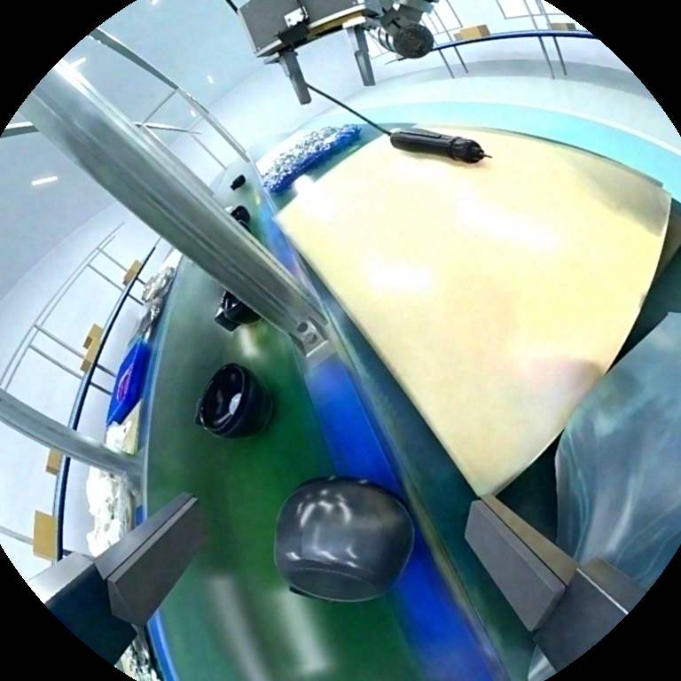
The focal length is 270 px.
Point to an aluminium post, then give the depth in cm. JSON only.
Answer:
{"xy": [200, 221], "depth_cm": 17.1}

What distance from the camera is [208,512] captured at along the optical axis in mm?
245

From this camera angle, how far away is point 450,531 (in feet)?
0.43

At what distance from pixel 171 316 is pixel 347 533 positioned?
782 millimetres

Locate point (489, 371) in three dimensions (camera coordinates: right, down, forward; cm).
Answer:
(8.6, 1.8, 14.2)

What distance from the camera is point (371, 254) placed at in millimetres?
258

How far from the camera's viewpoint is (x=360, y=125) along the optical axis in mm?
710

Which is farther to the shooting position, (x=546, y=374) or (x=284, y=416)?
(x=284, y=416)

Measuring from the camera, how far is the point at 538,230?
6.64 inches

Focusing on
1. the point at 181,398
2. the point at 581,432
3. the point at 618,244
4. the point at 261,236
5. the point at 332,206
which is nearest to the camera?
the point at 581,432

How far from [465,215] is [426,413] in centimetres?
18.7

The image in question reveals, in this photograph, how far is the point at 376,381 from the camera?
0.22 metres

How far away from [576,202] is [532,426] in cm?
20.6

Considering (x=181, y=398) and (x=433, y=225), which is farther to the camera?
(x=181, y=398)

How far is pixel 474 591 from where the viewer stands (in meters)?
0.10

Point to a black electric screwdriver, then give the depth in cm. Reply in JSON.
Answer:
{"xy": [413, 143], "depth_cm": 31.0}

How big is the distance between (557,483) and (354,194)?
0.40m

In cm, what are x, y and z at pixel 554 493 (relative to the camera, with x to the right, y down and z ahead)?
(12.5, 9.0, 10.7)

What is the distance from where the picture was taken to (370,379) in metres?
0.22
